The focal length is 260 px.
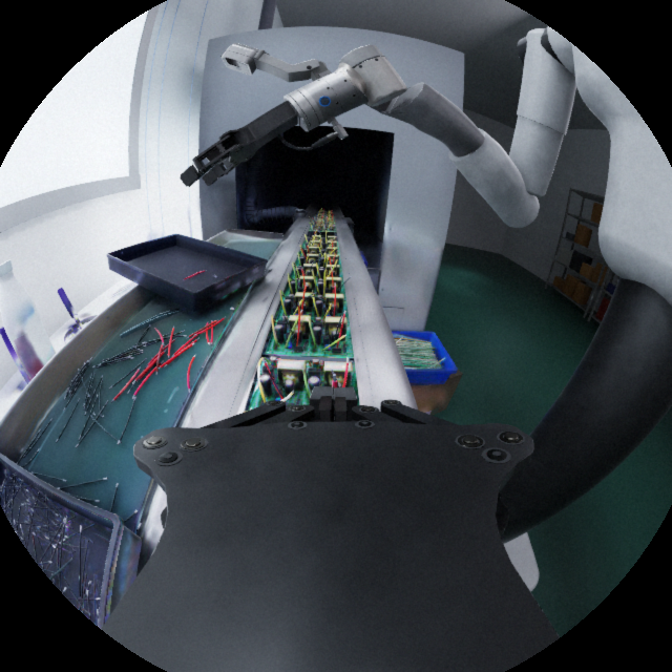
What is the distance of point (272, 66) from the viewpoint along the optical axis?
0.179 m

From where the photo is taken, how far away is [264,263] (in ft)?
1.284

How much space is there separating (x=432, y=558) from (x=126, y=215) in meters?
0.971

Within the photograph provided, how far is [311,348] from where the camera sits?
0.920 ft

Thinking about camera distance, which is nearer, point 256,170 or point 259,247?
point 259,247

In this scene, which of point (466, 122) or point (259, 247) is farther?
point (259, 247)

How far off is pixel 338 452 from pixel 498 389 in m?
1.661

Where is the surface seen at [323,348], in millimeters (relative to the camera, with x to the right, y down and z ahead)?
(-13, 13, 282)

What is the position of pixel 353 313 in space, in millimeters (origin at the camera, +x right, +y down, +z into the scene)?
(23, -30, 340)

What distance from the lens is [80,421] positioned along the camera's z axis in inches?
5.39

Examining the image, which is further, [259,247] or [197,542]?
[259,247]

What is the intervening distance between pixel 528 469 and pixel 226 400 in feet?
1.156

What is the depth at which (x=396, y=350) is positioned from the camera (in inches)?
10.88

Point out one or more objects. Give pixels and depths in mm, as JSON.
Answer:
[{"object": "black tray", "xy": [164, 255], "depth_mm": 390}, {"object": "green circuit board panel", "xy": [318, 308], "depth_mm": 334}]

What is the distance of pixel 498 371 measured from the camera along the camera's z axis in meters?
1.491

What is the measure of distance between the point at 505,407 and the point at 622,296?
4.481ft

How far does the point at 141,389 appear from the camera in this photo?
0.183 meters

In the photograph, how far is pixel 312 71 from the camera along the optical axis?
0.193 metres
